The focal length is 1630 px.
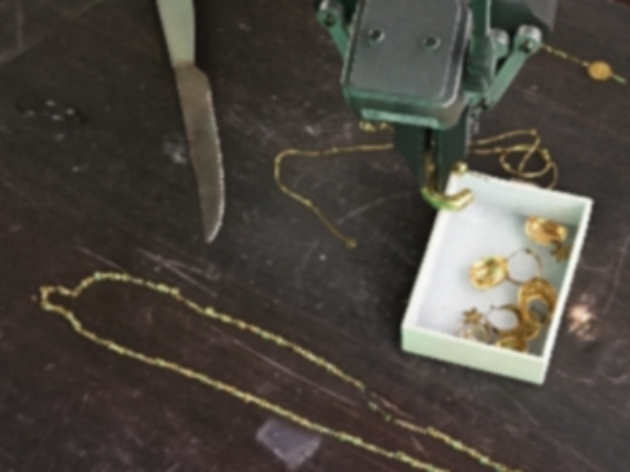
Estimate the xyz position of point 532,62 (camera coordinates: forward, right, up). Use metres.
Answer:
(0.803, 0.107, 0.085)

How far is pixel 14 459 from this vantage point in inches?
28.46

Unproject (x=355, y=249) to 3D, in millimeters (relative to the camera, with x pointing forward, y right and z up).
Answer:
(760, 19, -6)

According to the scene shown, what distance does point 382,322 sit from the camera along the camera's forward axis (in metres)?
0.740

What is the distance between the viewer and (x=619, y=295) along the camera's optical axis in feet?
2.419

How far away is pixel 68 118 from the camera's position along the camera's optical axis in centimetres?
80.9

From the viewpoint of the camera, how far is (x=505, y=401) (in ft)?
2.351

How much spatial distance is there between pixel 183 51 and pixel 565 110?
0.624ft

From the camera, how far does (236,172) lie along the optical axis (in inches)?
30.94

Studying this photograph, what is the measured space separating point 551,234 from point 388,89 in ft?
0.661

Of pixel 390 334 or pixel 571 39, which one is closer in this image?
pixel 390 334

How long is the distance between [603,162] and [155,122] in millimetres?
218

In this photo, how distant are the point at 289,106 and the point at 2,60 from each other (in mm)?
150

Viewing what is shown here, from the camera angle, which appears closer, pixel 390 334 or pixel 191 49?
pixel 390 334

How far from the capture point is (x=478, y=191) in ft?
2.479

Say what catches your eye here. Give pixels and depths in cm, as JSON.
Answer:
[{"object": "small white box tray", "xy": [438, 280], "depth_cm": 74.7}]

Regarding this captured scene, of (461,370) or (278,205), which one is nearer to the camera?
(461,370)

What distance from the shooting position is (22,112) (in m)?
0.813
